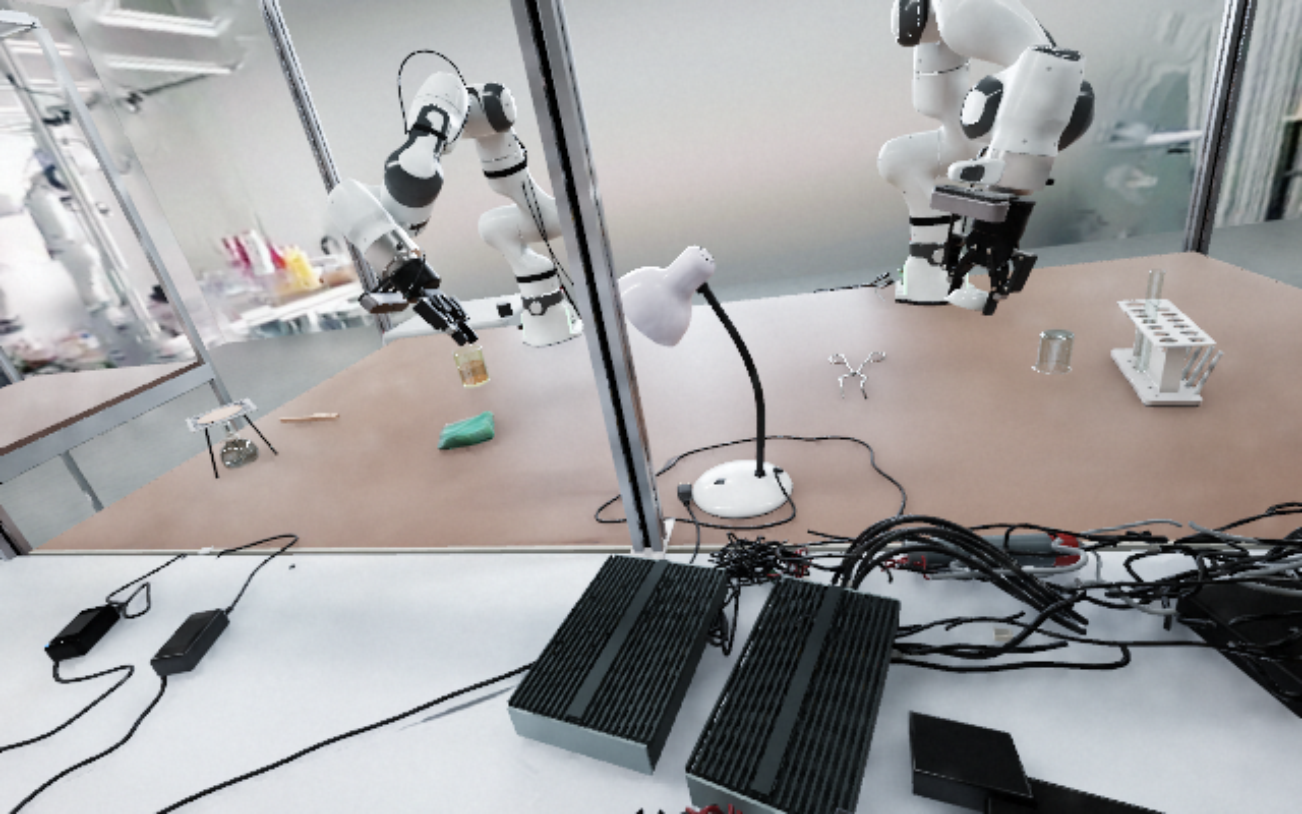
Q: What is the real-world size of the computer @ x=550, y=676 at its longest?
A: roughly 229 mm
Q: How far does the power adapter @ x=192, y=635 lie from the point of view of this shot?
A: roughly 762 mm
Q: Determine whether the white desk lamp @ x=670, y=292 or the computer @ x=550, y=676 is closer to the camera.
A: the computer
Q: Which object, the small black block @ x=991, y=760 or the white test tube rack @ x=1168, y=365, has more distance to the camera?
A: the white test tube rack
